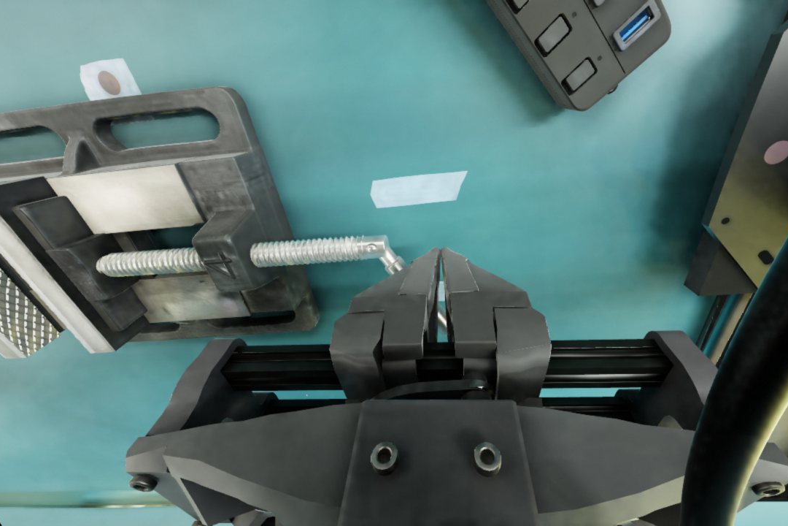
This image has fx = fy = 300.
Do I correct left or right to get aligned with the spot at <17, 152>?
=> Left
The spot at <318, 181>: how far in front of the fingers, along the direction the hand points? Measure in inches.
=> 1.4 in
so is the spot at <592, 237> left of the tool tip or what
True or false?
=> False
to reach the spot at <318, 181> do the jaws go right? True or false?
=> False
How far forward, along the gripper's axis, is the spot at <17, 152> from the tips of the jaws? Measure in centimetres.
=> 3.7 cm
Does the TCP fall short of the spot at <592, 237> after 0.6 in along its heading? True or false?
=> True
